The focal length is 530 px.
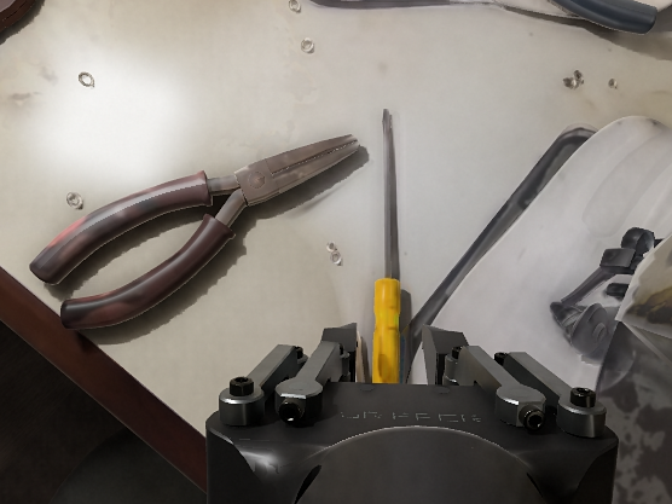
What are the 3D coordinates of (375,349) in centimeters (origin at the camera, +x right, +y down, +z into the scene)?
(1.9, 4.7, 25.0)

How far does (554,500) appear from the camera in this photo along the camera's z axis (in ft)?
0.326

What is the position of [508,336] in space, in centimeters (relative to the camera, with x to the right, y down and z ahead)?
(8.7, 4.3, 26.2)

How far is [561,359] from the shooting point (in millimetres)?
261

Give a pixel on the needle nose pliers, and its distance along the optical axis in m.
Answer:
(121, 307), 0.241 m

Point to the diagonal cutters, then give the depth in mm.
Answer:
[625, 10], 273 mm

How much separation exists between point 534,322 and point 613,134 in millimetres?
114

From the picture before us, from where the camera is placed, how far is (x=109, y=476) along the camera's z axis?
0.678 m

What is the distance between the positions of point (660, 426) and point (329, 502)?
252 mm

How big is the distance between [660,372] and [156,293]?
0.834 ft

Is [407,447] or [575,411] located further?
[575,411]

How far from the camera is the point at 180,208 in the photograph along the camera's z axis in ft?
0.845

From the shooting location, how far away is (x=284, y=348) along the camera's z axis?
15.1cm

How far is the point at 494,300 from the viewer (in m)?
0.264

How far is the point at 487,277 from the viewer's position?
26.6cm

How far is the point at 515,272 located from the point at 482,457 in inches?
7.76

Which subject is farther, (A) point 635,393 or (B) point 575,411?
(A) point 635,393

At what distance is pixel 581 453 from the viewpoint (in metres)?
0.107

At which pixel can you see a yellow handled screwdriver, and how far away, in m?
(384, 365), 0.246 m
